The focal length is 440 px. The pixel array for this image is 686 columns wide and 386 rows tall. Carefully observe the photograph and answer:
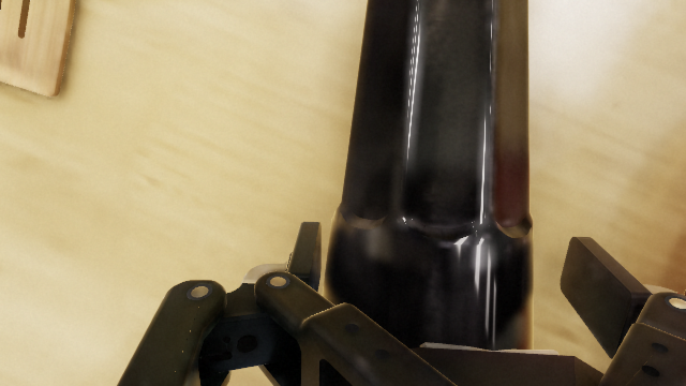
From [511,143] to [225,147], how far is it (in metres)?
0.12

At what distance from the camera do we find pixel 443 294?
124mm

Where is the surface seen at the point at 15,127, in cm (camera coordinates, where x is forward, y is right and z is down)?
(20.0, -14.8, -3.0)

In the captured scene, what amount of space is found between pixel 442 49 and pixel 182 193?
0.13 metres

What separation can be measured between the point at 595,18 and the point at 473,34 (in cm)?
8.0

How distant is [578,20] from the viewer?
173 millimetres

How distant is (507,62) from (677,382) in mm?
90

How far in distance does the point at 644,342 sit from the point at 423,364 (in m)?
0.05

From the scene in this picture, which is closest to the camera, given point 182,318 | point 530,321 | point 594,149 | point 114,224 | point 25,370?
point 182,318

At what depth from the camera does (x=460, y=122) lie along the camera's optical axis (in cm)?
12.7

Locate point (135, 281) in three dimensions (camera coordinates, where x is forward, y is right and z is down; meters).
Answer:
(0.211, -0.099, 0.042)

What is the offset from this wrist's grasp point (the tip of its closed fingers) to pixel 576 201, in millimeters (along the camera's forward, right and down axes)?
(19, 63, -13)

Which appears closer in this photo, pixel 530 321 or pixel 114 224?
pixel 530 321

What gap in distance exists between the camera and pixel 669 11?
0.17 metres

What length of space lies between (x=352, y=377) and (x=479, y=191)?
0.07 m

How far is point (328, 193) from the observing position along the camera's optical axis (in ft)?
0.64

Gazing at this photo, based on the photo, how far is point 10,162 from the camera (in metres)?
0.20

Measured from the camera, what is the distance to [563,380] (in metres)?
0.09

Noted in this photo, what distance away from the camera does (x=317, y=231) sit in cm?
14.5

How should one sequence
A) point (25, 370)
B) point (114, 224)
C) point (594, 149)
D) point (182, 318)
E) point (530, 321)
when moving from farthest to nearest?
point (25, 370) → point (114, 224) → point (594, 149) → point (530, 321) → point (182, 318)

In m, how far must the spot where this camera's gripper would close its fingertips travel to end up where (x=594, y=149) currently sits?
0.08

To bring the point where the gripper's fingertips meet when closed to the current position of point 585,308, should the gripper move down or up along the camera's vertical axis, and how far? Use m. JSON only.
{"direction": "down", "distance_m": 0.020}

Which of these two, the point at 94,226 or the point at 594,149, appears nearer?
the point at 594,149

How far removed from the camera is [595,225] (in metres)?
0.19

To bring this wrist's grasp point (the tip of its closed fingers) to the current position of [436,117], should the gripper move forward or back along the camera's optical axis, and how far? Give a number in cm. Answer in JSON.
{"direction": "back", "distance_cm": 4.1}

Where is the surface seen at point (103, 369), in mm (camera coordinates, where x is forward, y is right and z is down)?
(222, -120, 89)

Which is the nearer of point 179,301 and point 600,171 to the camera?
point 179,301
